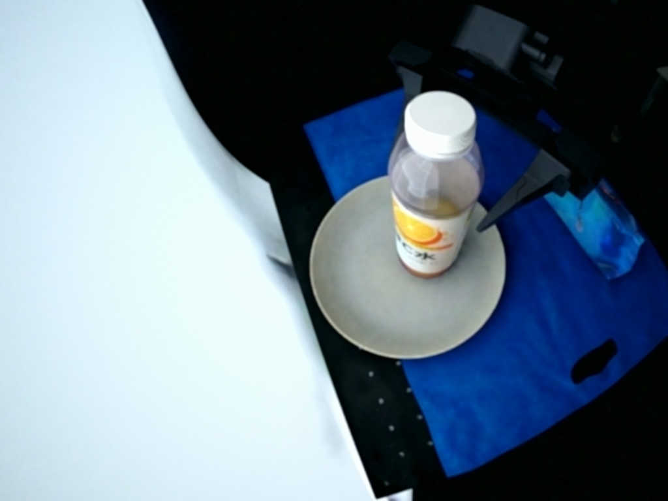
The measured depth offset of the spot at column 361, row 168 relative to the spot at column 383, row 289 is 68 millimeters.
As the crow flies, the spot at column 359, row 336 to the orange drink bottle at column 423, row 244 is 116 millimeters.
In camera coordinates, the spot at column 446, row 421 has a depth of 265 millimeters.
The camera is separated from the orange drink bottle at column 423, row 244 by 243 millimeters.
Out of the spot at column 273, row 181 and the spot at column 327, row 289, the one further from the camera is the spot at column 273, row 181.
